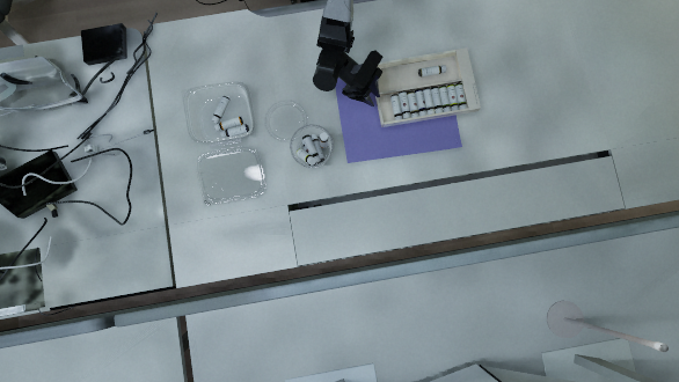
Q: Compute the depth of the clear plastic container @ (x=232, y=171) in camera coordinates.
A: 1.35 meters.
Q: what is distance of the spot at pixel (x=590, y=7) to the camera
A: 1.44 meters.
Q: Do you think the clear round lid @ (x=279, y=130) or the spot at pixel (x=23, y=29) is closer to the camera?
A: The clear round lid @ (x=279, y=130).
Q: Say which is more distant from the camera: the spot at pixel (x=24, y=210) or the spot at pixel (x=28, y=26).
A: The spot at pixel (x=28, y=26).
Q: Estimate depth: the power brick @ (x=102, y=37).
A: 1.41 meters.
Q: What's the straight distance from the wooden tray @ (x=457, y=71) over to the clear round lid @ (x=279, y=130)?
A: 0.54 meters.
